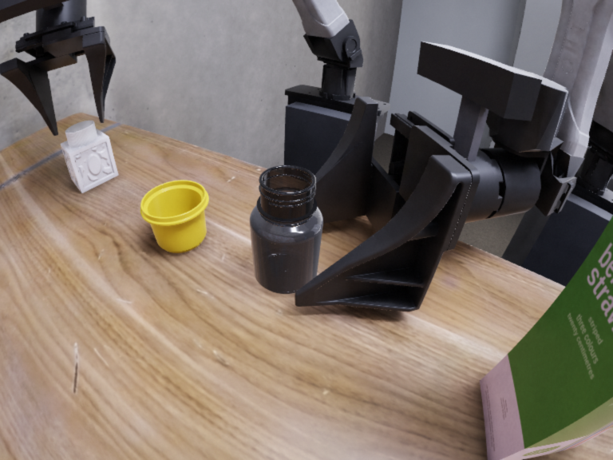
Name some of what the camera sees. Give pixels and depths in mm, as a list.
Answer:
- dark medicine bottle (291, 239): 179 mm
- white cube (92, 168): 294 mm
- white bottle cap (88, 131): 278 mm
- yellow container (177, 212): 259 mm

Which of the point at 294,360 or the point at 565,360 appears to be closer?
the point at 565,360

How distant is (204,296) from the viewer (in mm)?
207

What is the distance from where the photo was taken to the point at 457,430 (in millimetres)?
139

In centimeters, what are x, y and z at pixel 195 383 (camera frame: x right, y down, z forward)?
(-6.4, 8.8, 15.7)

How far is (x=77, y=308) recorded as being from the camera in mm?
184

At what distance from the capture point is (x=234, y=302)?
20.6cm

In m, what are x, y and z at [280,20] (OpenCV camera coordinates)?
(-0.101, -0.814, 1.029)

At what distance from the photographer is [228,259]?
23.7 cm

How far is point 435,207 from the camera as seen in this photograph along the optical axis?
0.139 metres

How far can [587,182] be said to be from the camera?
0.367 m

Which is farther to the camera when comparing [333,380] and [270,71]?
[270,71]

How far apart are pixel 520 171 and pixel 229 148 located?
1.038 metres

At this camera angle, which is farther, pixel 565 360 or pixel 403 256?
pixel 403 256

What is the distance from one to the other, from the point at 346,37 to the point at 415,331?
1.533 feet

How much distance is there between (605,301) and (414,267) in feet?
0.387

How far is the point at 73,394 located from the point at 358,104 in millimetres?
274

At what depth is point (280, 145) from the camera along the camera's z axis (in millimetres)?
1395
